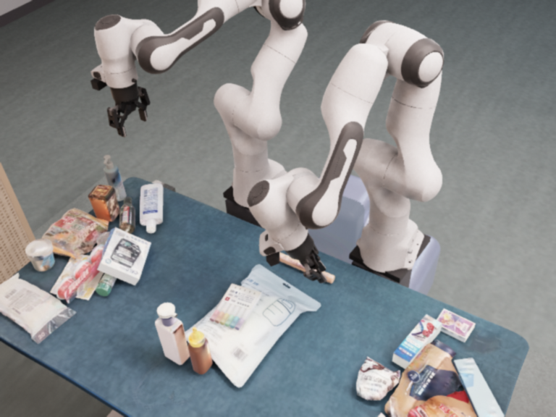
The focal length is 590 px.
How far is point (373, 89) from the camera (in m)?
1.292
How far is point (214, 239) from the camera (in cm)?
186.8
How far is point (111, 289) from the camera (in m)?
1.731
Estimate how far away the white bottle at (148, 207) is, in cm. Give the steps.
Real span ≈ 7.6 cm
Endpoints: (139, 207), (162, 208)
Span in pixels = √((162 - 139)² + (208 - 207)²) = 23 px
Distance from the camera = focal length · real span / span in pixels = 590 · 7.6 / 23 = 195.0 cm
